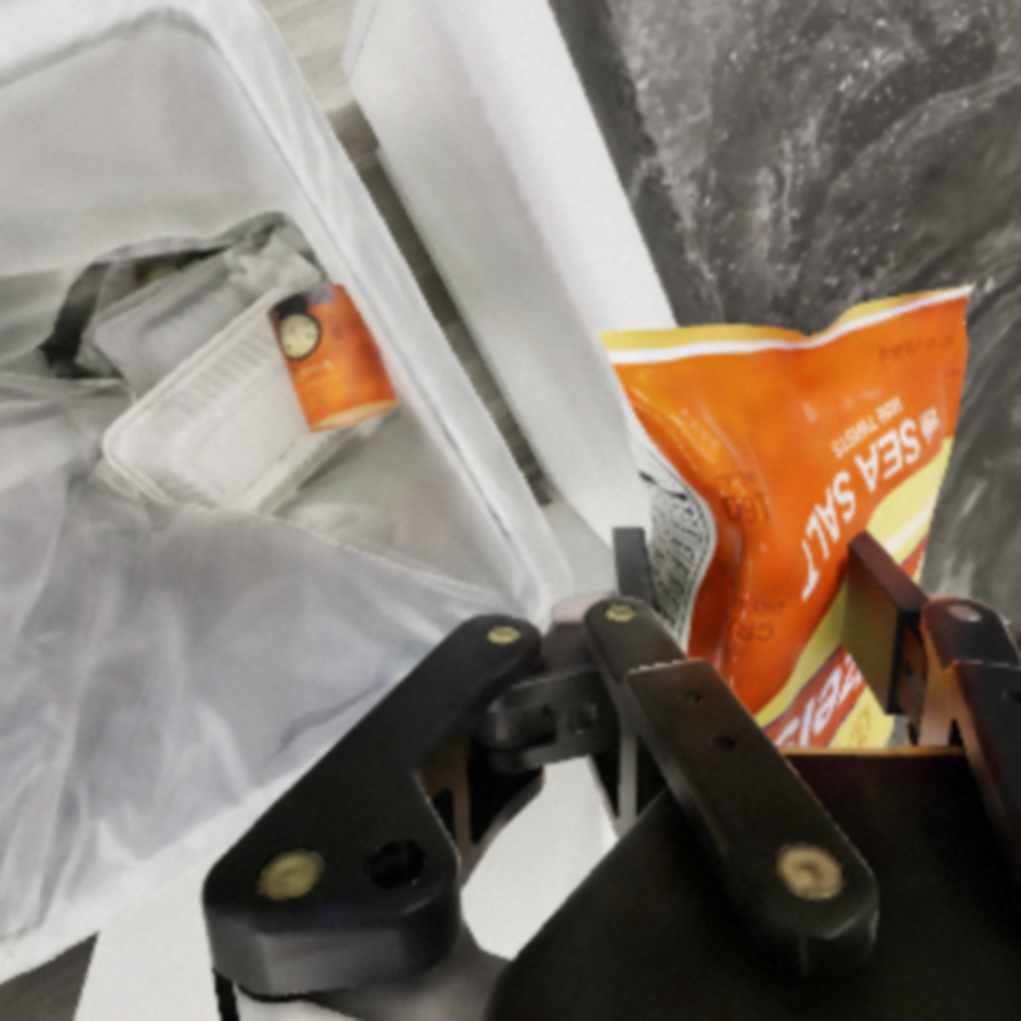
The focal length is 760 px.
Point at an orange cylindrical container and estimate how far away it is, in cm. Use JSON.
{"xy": [343, 371], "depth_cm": 60.7}
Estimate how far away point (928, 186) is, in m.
0.255
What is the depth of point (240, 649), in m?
0.458
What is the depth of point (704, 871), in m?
0.076
